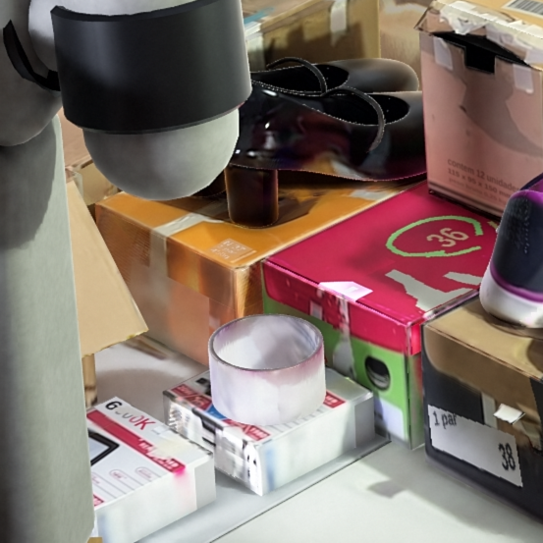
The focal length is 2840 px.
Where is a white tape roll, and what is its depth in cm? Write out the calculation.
Location: (250, 386)
Edges: (210, 373), (323, 365)
Span in the image = sqrt((323 - 210)^2 + (373 - 365)^2) = 113 px
Physical span ≈ 7.8 cm
Distance = focal length * physical span / span in the image = 2840 * 7.8 / 113 = 196.0 cm
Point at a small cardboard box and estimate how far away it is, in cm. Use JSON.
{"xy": [541, 94], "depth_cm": 198.9}
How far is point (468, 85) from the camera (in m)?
2.04
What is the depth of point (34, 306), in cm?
149.8
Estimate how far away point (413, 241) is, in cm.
205.4
